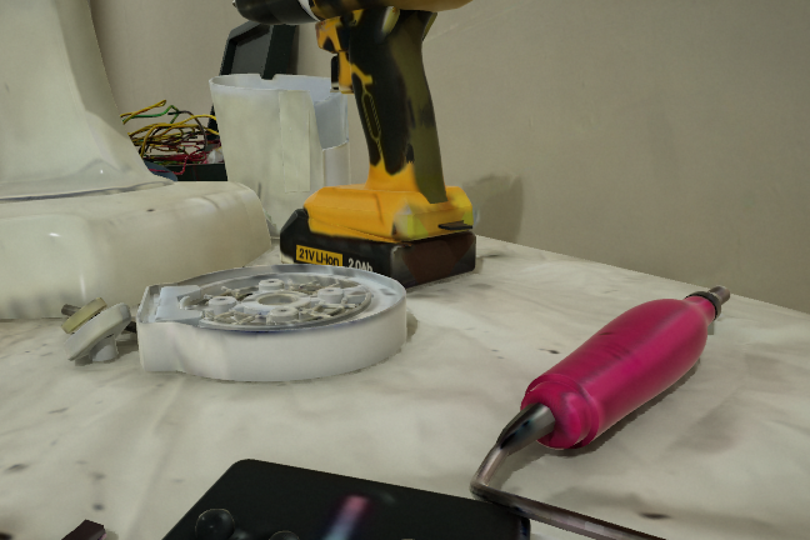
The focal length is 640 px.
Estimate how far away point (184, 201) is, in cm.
40.2
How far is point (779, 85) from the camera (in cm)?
34.6
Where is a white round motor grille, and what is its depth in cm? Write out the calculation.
Position in the image: (273, 340)
Edges: (136, 322), (406, 322)
Apparent size = 406 - 136 = 270 px
Actual size: about 11.0 cm
Distance from the camera = focal length * actual size / apparent size = 640 * 11.0 / 270 = 26.1 cm
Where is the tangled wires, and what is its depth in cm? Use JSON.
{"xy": [175, 158], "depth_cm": 94.6}
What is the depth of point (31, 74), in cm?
40.6
